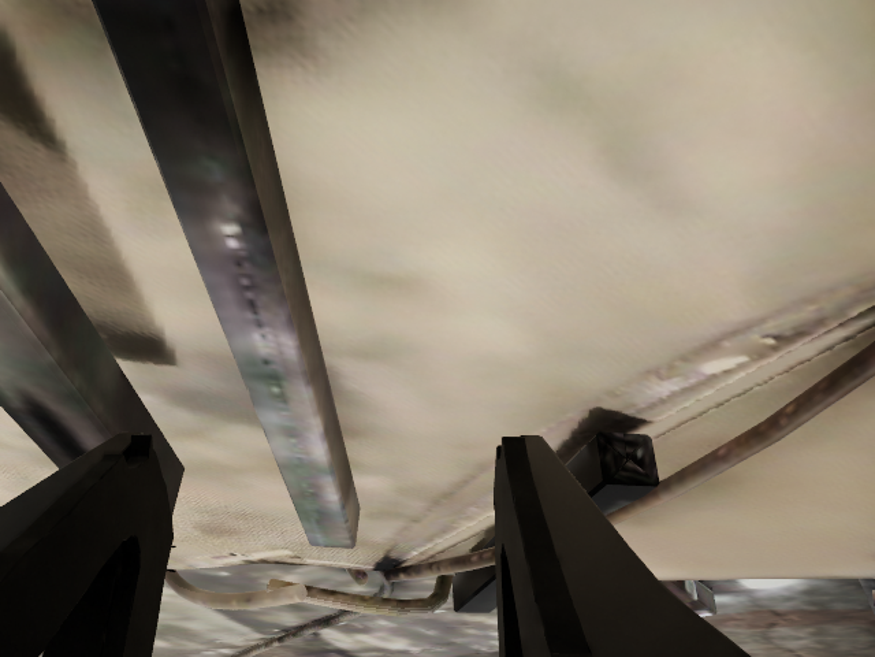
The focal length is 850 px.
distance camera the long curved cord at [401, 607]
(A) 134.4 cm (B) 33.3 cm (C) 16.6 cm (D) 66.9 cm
(B)
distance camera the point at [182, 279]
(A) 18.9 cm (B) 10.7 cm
(A)
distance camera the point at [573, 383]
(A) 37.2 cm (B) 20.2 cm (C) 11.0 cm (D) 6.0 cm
(B)
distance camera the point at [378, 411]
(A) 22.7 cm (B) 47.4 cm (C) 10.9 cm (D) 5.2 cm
(A)
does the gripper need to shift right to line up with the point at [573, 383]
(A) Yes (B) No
(A)
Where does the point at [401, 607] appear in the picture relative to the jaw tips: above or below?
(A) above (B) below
(B)
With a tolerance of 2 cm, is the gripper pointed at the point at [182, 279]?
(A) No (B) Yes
(A)
